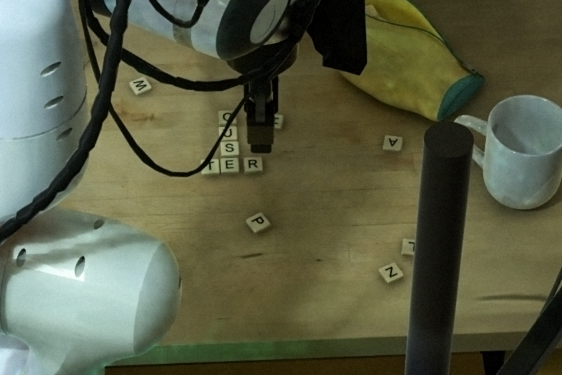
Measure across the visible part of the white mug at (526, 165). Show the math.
Physical span: about 11.3 cm
Opposite edges: (502, 100), (541, 204)
Apparent span = sqrt((541 - 502)^2 + (204 - 100)^2) = 111 px
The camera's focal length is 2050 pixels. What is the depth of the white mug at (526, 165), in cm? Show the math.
Depth = focal length * physical span / apparent span = 2050 * 11.3 / 111 = 208.7 cm
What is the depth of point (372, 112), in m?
2.174
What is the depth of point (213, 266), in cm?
204.8
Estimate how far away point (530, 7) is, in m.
2.268
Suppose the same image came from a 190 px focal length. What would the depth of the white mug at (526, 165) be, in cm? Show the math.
Depth = focal length * physical span / apparent span = 190 * 11.3 / 111 = 19.3 cm
